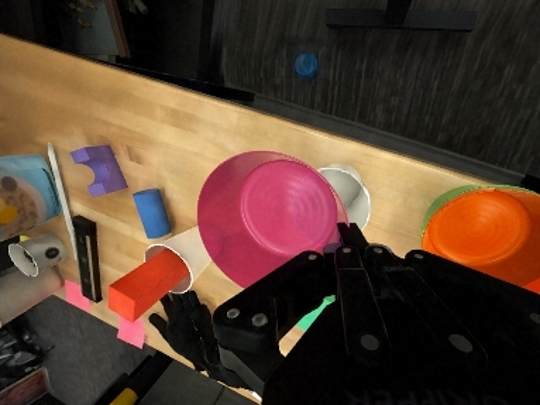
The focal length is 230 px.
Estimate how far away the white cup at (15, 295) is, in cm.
49.9
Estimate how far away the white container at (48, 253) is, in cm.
47.3
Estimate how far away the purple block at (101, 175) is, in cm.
35.0
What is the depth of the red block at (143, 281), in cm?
27.6
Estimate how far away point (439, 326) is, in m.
0.069
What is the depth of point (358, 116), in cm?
119.2
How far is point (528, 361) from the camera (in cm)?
6.5
